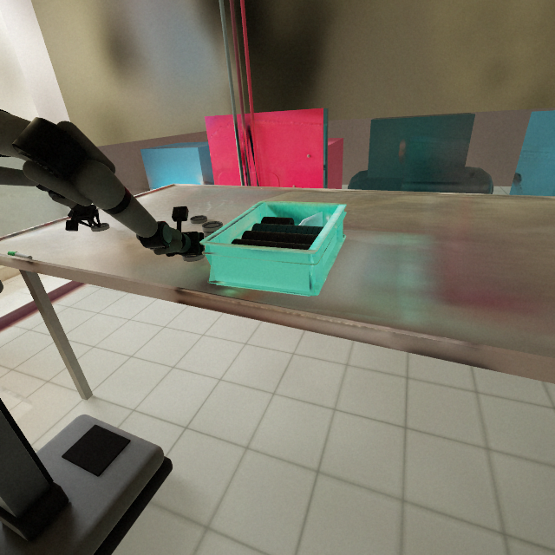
(1) Depth estimate for the green crate @ (316, 263), please.
Solution: 0.731 metres.
(2) the depth at the spot at pixel (248, 278)?
Solution: 0.825 metres.
(3) Can you tell how far the spot at pixel (223, 231) is from the camera?
Solution: 0.886 metres.
(4) I want to know how far the spot at pixel (63, 547) is from the camera.
Solution: 0.939 metres.
(5) Range to the spot at pixel (225, 283)?
Solution: 0.847 metres.
